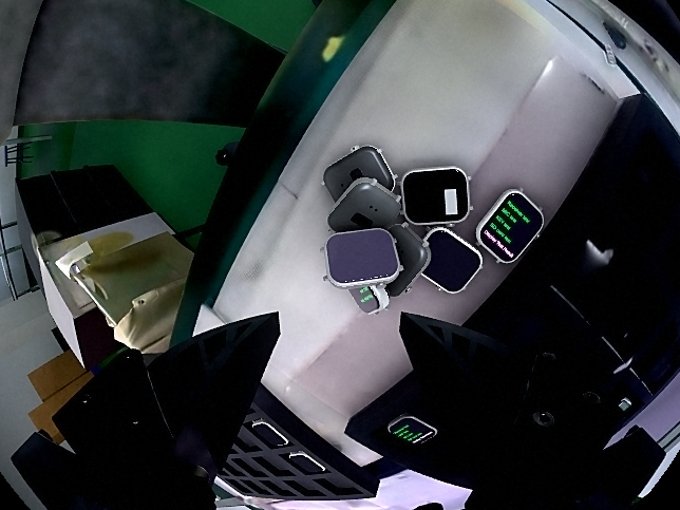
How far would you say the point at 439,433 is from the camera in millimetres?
232

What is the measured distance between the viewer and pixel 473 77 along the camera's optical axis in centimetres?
14.5

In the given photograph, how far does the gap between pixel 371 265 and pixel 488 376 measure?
101 millimetres

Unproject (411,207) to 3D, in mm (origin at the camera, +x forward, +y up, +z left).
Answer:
(175, 30, -46)

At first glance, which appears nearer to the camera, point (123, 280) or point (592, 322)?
point (592, 322)

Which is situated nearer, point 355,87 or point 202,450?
point 202,450

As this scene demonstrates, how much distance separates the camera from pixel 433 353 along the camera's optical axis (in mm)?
83

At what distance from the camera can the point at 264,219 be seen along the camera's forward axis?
0.232 m

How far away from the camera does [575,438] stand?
1.19 inches

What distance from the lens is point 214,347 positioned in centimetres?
8.6

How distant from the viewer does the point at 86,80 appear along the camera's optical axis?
3.64 inches

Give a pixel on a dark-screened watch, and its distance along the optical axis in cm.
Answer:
(444, 264), 18.0 cm

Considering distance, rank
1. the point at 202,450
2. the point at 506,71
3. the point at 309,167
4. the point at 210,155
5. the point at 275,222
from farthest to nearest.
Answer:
the point at 210,155
the point at 275,222
the point at 309,167
the point at 506,71
the point at 202,450

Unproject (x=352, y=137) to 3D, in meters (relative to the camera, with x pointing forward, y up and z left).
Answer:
(0.184, 0.082, -0.009)

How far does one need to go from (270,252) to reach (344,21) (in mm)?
203

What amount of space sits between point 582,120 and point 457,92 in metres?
0.096

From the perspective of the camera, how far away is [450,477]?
0.238 m

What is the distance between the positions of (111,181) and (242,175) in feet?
5.404
